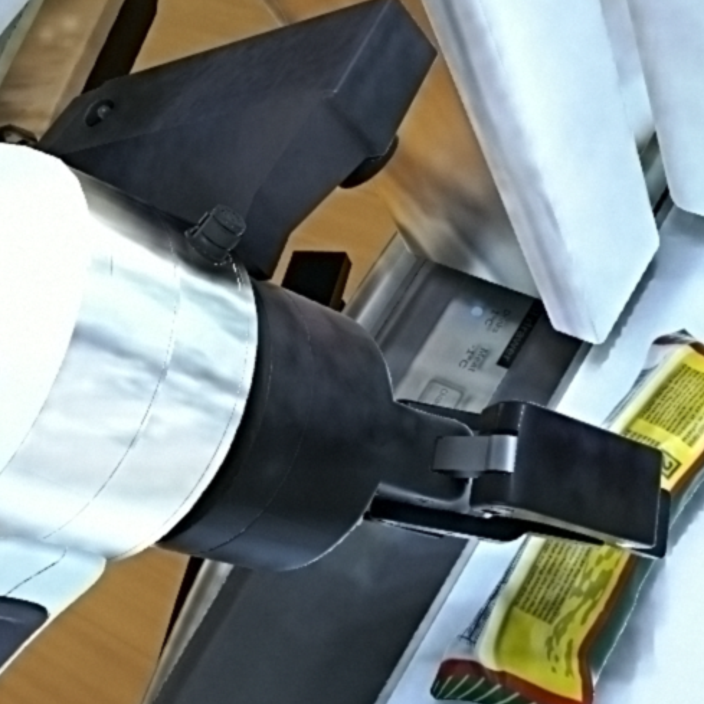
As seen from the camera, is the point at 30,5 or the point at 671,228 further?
the point at 30,5

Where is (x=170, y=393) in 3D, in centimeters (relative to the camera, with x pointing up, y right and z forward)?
(-0.9, -3.9, 27.0)

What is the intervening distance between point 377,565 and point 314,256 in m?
1.024

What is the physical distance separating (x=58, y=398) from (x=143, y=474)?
1.14 inches

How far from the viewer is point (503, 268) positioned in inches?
22.38

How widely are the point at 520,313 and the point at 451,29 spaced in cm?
25.2

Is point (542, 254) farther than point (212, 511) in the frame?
Yes

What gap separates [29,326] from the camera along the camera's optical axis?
0.250 metres

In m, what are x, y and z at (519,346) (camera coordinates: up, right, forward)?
(0.003, 0.079, 0.592)

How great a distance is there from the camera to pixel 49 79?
1.011 meters

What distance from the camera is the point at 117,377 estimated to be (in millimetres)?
262

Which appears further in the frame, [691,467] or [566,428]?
[691,467]

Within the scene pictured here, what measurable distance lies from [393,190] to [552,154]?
159 millimetres

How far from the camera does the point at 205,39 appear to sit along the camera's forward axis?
210.3 cm

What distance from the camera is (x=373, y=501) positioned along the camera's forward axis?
14.03 inches

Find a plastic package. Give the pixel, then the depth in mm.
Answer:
(513, 650), 432 mm

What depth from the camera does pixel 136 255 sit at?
0.270 m

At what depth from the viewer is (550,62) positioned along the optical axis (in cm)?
39.1
